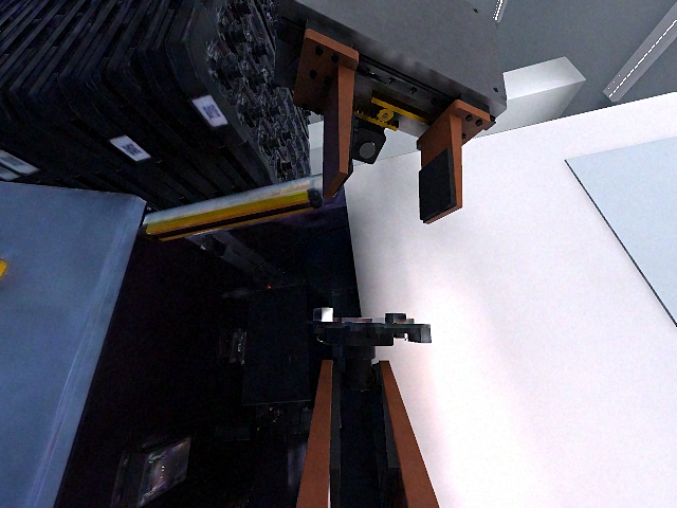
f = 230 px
In this image, the depth of the yellow light curtain post at (257, 207) is roughly 12 inches.
The depth at point (253, 216) is 13 inches.
In terms of distance to the camera, between point (648, 343) and point (109, 248) the larger belongs to point (109, 248).
Checking point (572, 248) against point (318, 309), the farther from the camera turns out to be point (572, 248).
The distance between the lens and point (584, 230) is 9 inches.
The picture puts point (259, 31) at a depth of 17 inches.
